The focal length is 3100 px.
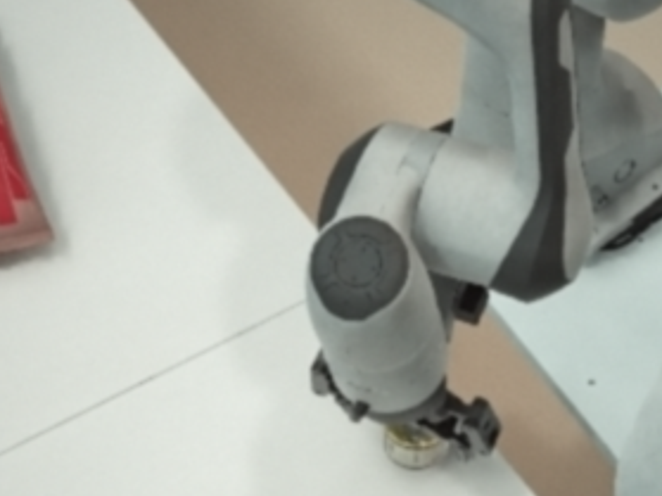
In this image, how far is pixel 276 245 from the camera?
100.67 inches

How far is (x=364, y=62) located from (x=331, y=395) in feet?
4.29

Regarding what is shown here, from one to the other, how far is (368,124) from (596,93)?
120.0cm

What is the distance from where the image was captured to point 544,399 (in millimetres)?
3405

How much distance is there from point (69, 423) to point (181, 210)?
0.766 ft

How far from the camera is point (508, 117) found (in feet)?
8.04

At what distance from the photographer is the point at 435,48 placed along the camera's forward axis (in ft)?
12.27

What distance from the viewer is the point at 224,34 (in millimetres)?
3752

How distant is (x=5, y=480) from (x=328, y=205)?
0.40 meters

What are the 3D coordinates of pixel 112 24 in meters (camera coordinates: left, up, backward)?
(0.189, 0.193, -2.714)

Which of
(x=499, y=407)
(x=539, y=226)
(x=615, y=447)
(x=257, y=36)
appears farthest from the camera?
(x=257, y=36)

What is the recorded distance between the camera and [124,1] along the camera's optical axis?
8.964 ft

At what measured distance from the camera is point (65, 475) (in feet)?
7.91

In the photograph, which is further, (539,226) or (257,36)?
(257,36)

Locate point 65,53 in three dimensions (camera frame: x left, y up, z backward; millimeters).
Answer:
(228, 167, -2693)

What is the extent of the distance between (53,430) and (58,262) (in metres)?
0.17

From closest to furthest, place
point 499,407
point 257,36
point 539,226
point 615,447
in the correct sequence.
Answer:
point 539,226
point 615,447
point 499,407
point 257,36

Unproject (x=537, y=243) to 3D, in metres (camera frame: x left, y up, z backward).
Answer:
(-0.141, 0.003, -2.123)

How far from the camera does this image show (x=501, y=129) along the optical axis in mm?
2463

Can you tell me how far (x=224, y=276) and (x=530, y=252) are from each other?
0.47 metres

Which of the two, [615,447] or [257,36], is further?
[257,36]

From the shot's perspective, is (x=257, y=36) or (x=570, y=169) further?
(x=257, y=36)

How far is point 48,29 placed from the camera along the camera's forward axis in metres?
2.71
